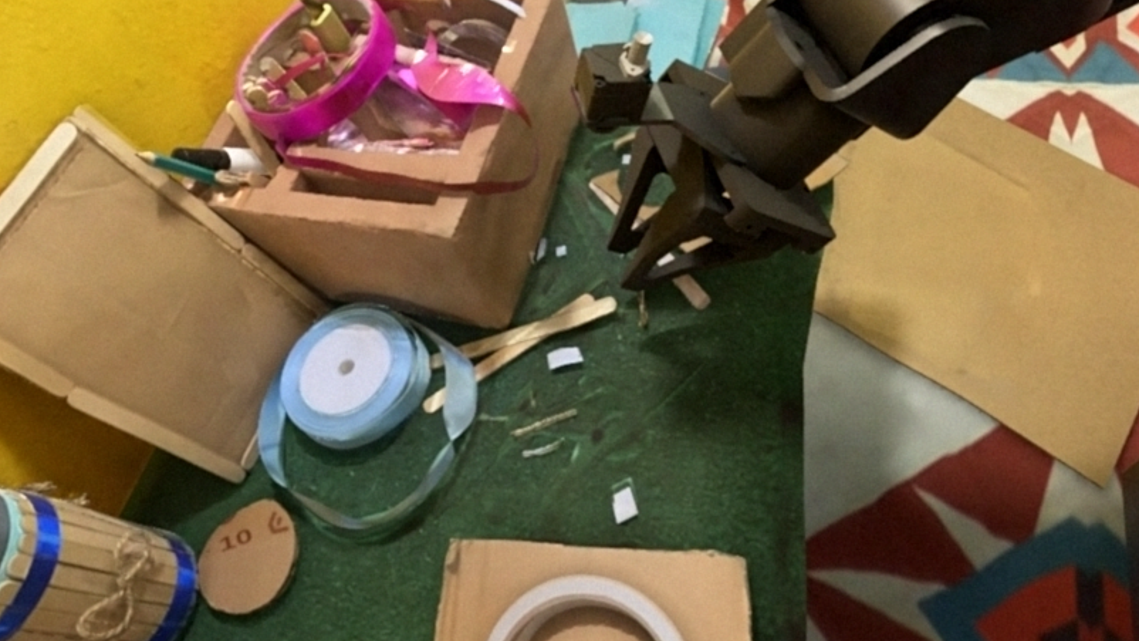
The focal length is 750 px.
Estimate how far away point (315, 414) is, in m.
0.44
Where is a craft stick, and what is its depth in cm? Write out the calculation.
Position in the image: (517, 334)
Opposite edges: (463, 354), (616, 303)
Apparent size = √((616 − 463)² + (354 − 303)²) = 161 px
Physical size ≈ 9.8 cm
Depth = focal length × physical size / apparent size = 750 × 9.8 / 161 = 45.7 cm
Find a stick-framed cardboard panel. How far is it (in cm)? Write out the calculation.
Position in the image: (74, 306)
Opposite edges: (66, 403), (221, 216)
Apparent size = √((221 − 66)² + (403 − 216)²) = 243 px
Physical size ≈ 13.1 cm
Depth = focal length × physical size / apparent size = 750 × 13.1 / 243 = 40.4 cm
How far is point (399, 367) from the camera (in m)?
0.45
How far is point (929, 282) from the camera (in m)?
0.71
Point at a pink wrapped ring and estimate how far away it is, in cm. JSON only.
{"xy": [382, 46], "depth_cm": 44.9}
